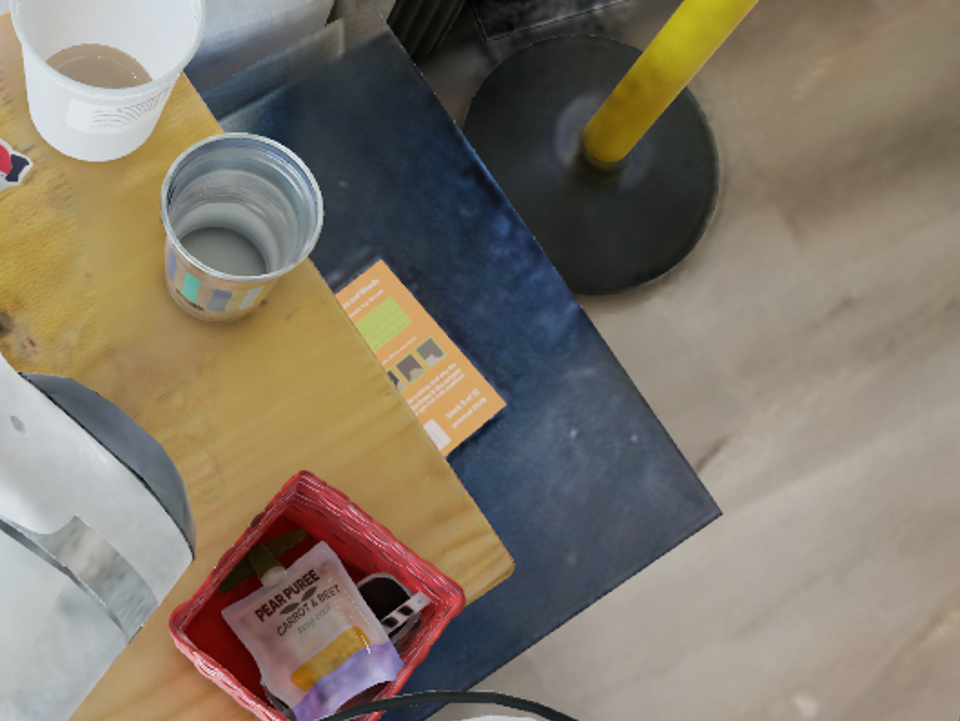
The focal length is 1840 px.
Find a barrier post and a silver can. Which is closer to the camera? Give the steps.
Barrier post: pixel (561, 108), depth ≈ 232.7 cm
Silver can: pixel (225, 244), depth ≈ 123.4 cm
Comparison: 123.4 < 232.7
Answer: silver can
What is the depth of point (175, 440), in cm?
119.3
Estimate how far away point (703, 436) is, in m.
2.31
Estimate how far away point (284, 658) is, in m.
1.13
